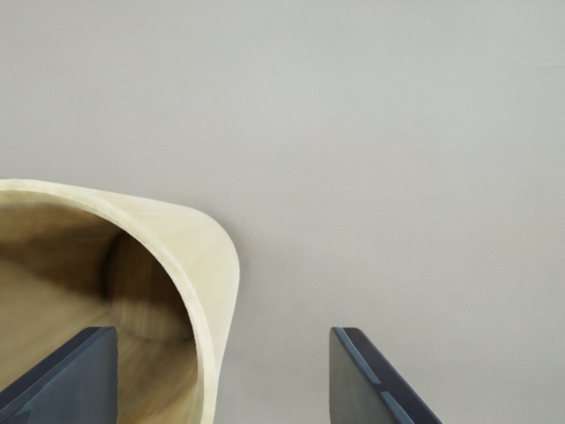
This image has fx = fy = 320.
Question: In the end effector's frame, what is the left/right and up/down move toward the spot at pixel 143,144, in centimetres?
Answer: 5.9 centimetres to the left / 7.4 centimetres up.

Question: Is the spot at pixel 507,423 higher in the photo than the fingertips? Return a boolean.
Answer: False.

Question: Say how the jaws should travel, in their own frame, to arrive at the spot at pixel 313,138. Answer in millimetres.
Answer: 45 millimetres to the right / 78 millimetres up / 127 millimetres forward.

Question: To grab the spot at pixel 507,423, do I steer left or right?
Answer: Right.

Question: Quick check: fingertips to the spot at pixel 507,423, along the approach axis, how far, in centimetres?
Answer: About 12.3 centimetres.

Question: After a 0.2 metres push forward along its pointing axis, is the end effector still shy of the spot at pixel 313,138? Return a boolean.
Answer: False

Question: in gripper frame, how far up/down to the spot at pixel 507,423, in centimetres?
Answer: 9.5 centimetres down.

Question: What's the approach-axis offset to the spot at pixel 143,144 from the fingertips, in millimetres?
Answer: About 127 millimetres.

